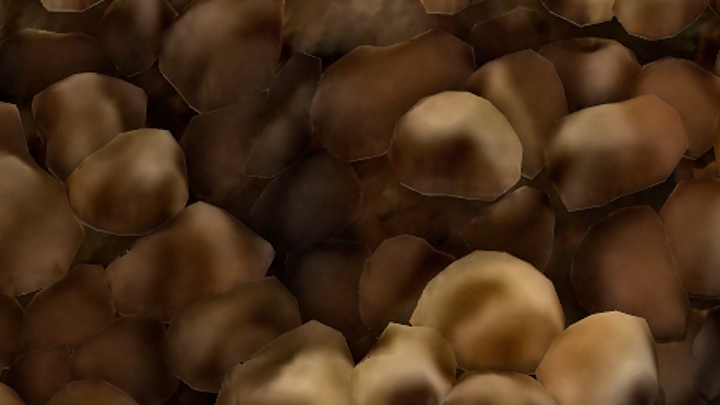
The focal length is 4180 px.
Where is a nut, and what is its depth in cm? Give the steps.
Position in the image: (509, 327)
Opposite edges: (434, 276), (547, 350)
Span in pixels = √((547 - 434)² + (350 - 276)²) = 135 px
Real span ≈ 1.6 cm
Distance from the camera = focal length × real span / span in pixels = 4180 × 1.6 / 135 = 49.5 cm
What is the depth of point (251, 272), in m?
0.512
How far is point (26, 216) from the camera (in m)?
0.520
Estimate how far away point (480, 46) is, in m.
0.517
